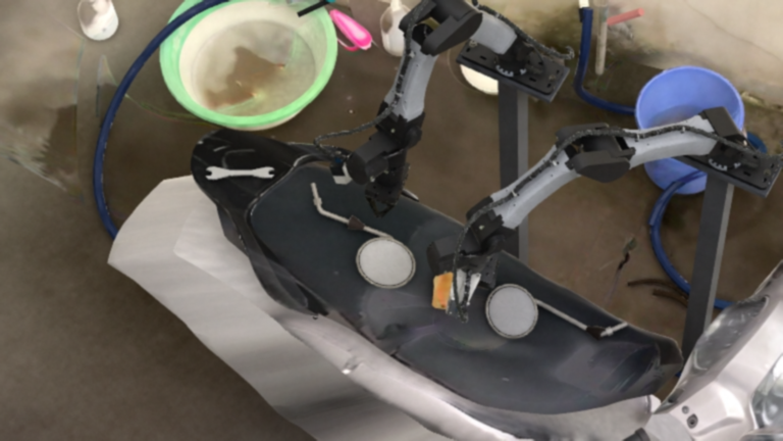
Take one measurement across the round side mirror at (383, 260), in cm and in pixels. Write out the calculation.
True size ~ 11.9 cm
Opposite edges: (357, 251), (414, 272)
Size in pixels = sqrt((414 - 357)**2 + (272 - 251)**2) = 61 px
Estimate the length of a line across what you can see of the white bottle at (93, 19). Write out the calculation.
True size ~ 10.3 cm
Opposite edges: (79, 19), (118, 19)
Size in pixels = 118 - 79 = 39 px
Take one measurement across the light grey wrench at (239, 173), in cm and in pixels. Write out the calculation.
True size ~ 11.3 cm
Opposite edges: (212, 173), (268, 173)
Size in pixels = 268 - 212 = 56 px
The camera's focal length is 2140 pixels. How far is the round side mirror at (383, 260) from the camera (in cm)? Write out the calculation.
Distance from the camera = focal length * true size / size in pixels = 2140 * 11.9 / 61 = 417.5 cm
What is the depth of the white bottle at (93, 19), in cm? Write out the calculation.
Distance from the camera = focal length * true size / size in pixels = 2140 * 10.3 / 39 = 565.2 cm
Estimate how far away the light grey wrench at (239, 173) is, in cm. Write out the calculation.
Distance from the camera = focal length * true size / size in pixels = 2140 * 11.3 / 56 = 431.8 cm
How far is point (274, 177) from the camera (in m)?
4.30
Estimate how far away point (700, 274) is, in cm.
450.7
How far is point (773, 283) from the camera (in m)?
3.94
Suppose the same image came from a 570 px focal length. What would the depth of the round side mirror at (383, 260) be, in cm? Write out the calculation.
Distance from the camera = focal length * true size / size in pixels = 570 * 11.9 / 61 = 111.2 cm
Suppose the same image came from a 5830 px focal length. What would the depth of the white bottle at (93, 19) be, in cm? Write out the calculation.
Distance from the camera = focal length * true size / size in pixels = 5830 * 10.3 / 39 = 1539.7 cm
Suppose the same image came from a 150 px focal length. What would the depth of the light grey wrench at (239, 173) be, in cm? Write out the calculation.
Distance from the camera = focal length * true size / size in pixels = 150 * 11.3 / 56 = 30.3 cm
